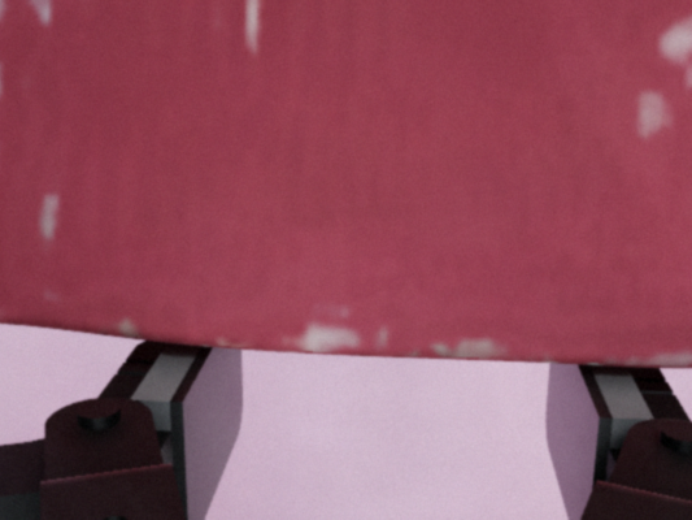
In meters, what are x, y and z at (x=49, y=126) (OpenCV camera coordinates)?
(-0.038, -0.017, 0.128)

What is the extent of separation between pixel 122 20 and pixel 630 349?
7.8 centimetres

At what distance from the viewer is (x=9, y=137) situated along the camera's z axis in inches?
5.04

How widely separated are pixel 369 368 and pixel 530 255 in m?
0.162

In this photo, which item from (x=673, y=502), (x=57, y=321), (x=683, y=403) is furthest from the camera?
(x=683, y=403)

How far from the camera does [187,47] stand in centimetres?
12.5

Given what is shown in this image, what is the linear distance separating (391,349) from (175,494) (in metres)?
0.045

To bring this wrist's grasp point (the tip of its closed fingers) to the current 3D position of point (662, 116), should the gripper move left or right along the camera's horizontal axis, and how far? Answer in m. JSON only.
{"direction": "right", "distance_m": 0.032}

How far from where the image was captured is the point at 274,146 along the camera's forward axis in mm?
126

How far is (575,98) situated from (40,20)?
0.227ft

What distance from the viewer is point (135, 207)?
12.8 centimetres

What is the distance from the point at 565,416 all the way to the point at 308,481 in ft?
0.522

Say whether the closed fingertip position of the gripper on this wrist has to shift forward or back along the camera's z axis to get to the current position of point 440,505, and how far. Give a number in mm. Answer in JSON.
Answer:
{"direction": "forward", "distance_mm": 131}

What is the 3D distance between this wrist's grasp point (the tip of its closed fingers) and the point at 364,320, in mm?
29

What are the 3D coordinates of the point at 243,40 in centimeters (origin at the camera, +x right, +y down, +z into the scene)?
(-1.3, -2.8, 12.5)

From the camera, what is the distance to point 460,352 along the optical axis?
0.415 ft

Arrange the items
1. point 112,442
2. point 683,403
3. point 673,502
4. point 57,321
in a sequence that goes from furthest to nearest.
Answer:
1. point 683,403
2. point 57,321
3. point 112,442
4. point 673,502

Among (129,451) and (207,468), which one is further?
(207,468)

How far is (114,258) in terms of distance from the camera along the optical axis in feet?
0.421

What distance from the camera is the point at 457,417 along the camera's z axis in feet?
0.924

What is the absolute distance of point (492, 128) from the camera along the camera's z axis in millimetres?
123

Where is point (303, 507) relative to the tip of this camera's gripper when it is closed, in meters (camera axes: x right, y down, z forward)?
(-0.020, 0.054, 0.135)

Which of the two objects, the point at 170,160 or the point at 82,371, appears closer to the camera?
the point at 170,160

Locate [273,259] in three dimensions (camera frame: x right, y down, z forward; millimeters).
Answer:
(-9, 0, 127)

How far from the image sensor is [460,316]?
0.126 metres
